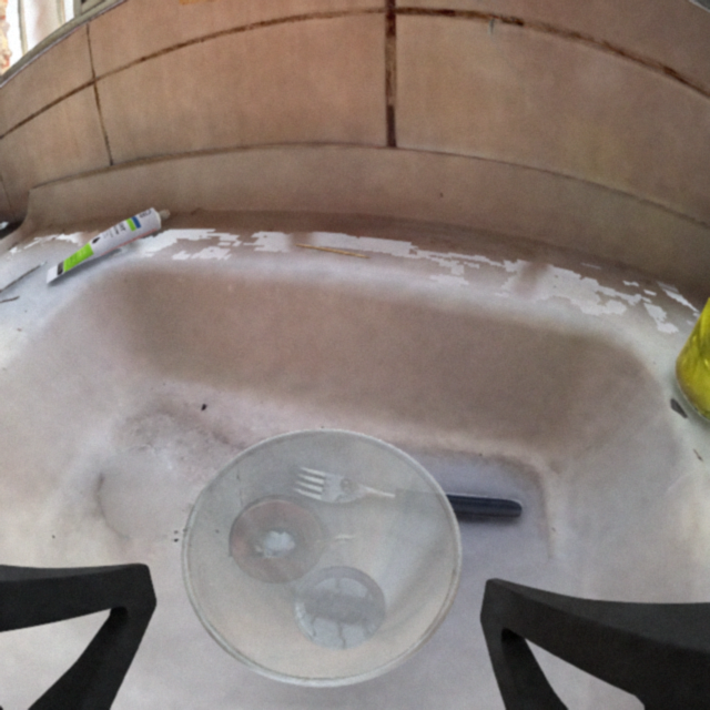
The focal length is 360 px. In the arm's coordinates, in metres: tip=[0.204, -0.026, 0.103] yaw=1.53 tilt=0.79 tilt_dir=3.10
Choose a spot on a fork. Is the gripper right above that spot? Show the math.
Fork: at (507, 509)
Where the gripper would land: (333, 631)
Gap right in the picture ≈ 0.110 m
Gap up in the picture ≈ 0.070 m
Picture right, in the arm's axes = (cos(yaw), sin(yaw)) = (cos(1.53), sin(1.53)) = (0.041, 0.999)
Picture up, in the arm's axes = (-sin(yaw), cos(yaw)) = (-0.999, 0.041)
Move = gap right × picture right + gap up × picture up = 0.110 × (0.041, 0.999) + 0.070 × (-0.999, 0.041) = (-0.065, 0.113) m
New position = tip + move = (0.204, -0.026) + (-0.065, 0.113) = (0.139, 0.087) m
Distance to move = √((-0.065)² + 0.113²) = 0.130 m
Lined up (within 0.02 m)? 0.130 ≥ 0.02, so no
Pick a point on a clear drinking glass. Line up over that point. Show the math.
Clear drinking glass: at (345, 545)
Where the gripper would land: (333, 631)
Gap right in the picture ≈ 0.007 m
Gap up in the picture ≈ 0.040 m
Picture right, in the arm's axes = (cos(yaw), sin(yaw)) = (cos(1.53), sin(1.53)) = (0.041, 0.999)
Picture up, in the arm's axes = (-sin(yaw), cos(yaw)) = (-0.999, 0.041)
Move = gap right × picture right + gap up × picture up = 0.007 × (0.041, 0.999) + 0.040 × (-0.999, 0.041) = (-0.040, 0.009) m
New position = tip + move = (0.204, -0.026) + (-0.040, 0.009) = (0.164, -0.017) m
Distance to move = √((-0.040)² + 0.009²) = 0.041 m
Lined up before the move (within 0.02 m)? 0.041 ≥ 0.02, so no
